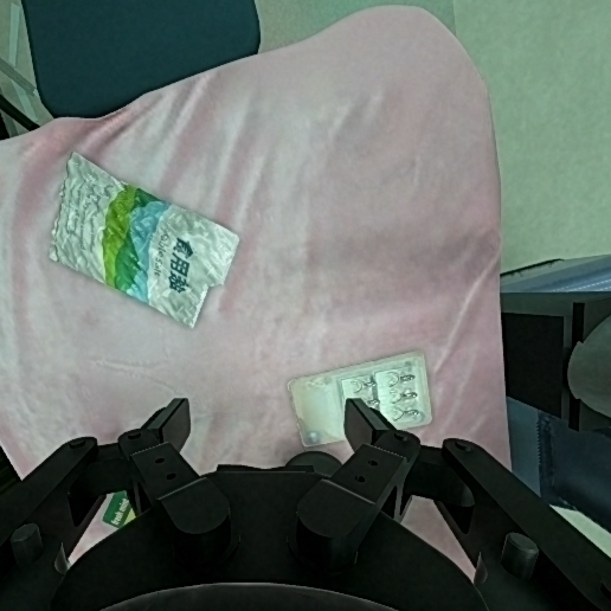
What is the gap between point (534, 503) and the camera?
0.225 feet

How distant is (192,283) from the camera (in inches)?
12.55

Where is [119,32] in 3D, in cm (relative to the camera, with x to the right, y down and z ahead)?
(-44.4, -58.8, 69.1)

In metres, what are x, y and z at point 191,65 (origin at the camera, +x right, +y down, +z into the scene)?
(-0.286, -0.517, 0.715)

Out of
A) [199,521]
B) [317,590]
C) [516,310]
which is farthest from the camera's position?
[516,310]

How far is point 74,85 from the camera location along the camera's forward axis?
2.204 ft

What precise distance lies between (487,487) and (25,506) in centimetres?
12.3

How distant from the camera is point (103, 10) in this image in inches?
27.03

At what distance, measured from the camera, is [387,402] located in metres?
0.359

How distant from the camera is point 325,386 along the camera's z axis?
13.84 inches

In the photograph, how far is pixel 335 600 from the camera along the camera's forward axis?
20 millimetres

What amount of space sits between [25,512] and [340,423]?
35.4 cm

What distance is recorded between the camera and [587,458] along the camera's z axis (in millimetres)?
501

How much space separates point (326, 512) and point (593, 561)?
52 millimetres

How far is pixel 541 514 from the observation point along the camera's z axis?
0.214ft

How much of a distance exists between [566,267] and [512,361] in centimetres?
52.9

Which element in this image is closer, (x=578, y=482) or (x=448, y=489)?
(x=448, y=489)

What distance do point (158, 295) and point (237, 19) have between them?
2.379ft

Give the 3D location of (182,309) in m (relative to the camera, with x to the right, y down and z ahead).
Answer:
(-0.160, 0.015, 0.318)

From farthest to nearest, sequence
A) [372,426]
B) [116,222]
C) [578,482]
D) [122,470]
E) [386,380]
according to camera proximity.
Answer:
[578,482] > [386,380] > [116,222] > [372,426] > [122,470]

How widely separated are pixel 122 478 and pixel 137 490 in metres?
0.023

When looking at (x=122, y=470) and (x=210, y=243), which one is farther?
(x=210, y=243)

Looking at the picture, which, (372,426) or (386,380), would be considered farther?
(386,380)
